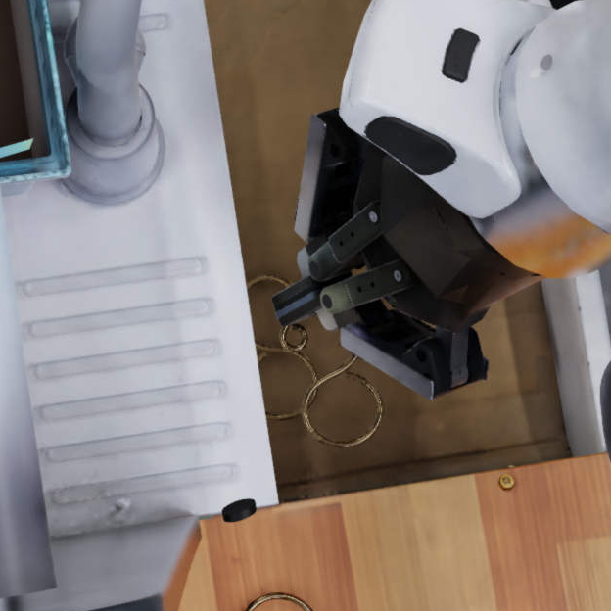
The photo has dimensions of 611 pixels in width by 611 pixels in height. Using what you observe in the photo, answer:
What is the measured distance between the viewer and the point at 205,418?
859mm

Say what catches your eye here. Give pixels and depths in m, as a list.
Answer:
- gold hook [370, 384]: 0.877 m

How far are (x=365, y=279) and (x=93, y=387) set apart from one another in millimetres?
137

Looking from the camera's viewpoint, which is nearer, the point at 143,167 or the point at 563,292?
the point at 143,167

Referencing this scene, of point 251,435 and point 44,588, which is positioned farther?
point 251,435

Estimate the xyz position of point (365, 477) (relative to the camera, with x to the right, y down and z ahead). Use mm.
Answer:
(29, 83, 953)

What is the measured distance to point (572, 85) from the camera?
64.8 centimetres

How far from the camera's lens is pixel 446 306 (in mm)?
775

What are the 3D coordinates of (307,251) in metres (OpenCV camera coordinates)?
(0.001, -0.023, 0.844)

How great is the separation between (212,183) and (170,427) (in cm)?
10.9

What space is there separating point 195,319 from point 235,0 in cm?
19.4

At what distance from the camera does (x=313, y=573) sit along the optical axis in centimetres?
85.6

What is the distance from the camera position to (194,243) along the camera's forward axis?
0.87 meters

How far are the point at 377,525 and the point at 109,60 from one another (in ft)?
0.89

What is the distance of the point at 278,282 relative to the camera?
3.183 feet

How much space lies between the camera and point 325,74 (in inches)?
38.29

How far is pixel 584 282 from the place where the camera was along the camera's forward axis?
893mm

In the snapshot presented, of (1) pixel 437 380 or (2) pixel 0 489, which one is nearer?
(2) pixel 0 489
